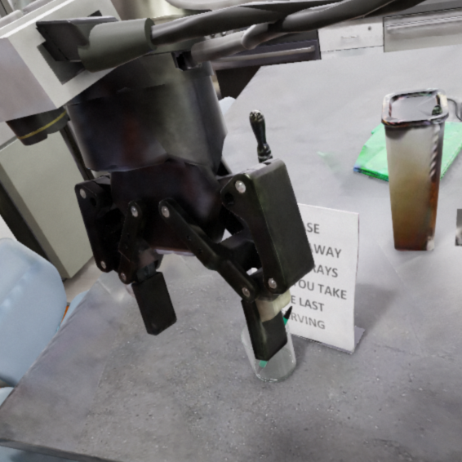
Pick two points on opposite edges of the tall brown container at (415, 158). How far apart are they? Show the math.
Actual size ≈ 8.9 cm
Edges: (389, 189), (439, 185)
Apparent size = √((439 − 389)² + (189 − 185)²) = 50 px
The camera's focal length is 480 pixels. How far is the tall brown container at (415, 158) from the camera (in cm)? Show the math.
Distance = focal length × actual size / apparent size = 480 × 8.9 / 50 = 85.4 cm
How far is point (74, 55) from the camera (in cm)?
12.8
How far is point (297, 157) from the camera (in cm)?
140.8
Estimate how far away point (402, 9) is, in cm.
11.9
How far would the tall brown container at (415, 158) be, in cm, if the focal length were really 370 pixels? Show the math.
Distance = focal length × actual size / apparent size = 370 × 8.9 / 50 = 65.9 cm
